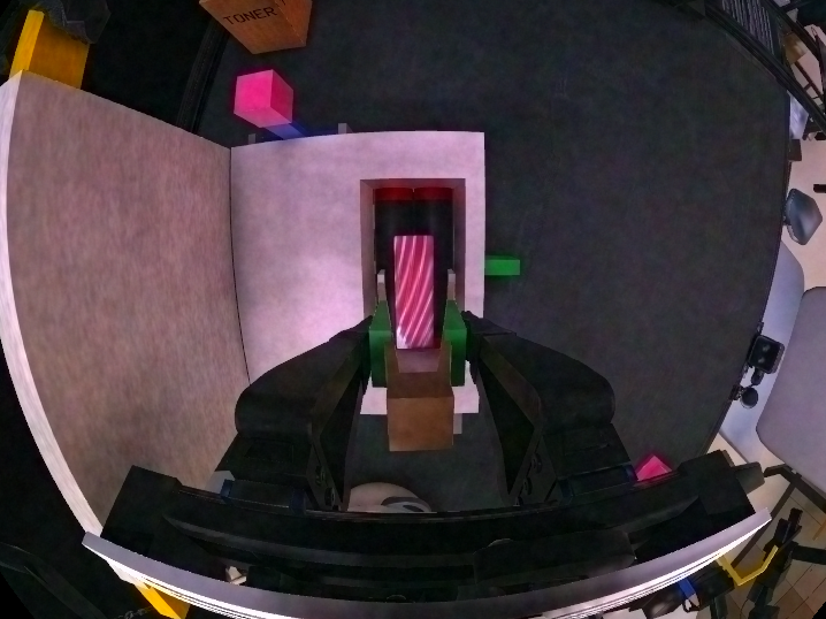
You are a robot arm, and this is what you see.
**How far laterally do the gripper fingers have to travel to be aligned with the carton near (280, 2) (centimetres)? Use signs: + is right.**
-10.4

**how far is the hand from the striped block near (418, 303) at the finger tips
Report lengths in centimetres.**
8.4

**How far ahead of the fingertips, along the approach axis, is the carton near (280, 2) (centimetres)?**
16.0

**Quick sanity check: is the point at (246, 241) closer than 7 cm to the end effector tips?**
no

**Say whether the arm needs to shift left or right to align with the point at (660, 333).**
right

